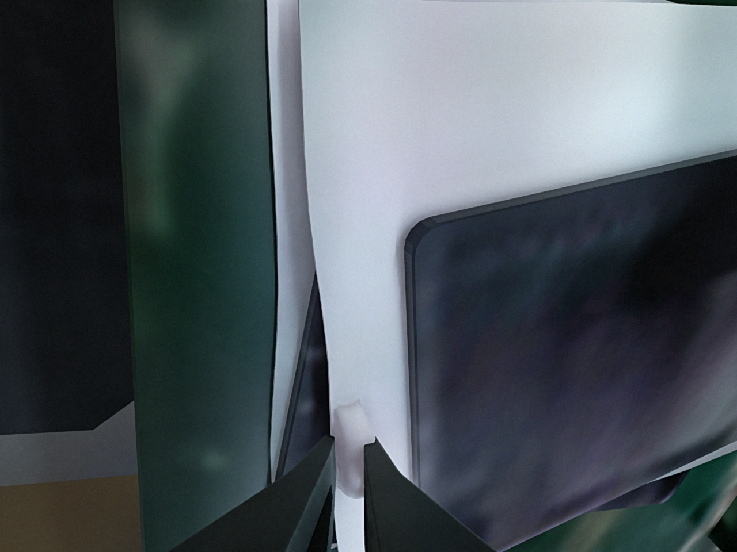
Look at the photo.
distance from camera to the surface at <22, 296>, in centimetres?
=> 56.9 centimetres.
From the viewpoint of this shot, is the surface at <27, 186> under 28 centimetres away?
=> No.
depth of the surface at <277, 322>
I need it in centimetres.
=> Roughly 13.0 centimetres from the viewpoint.
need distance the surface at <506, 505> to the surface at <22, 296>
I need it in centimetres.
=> I get 61.8 centimetres.
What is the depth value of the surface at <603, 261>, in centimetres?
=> It's 13.6 centimetres away.
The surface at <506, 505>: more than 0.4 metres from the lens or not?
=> No.
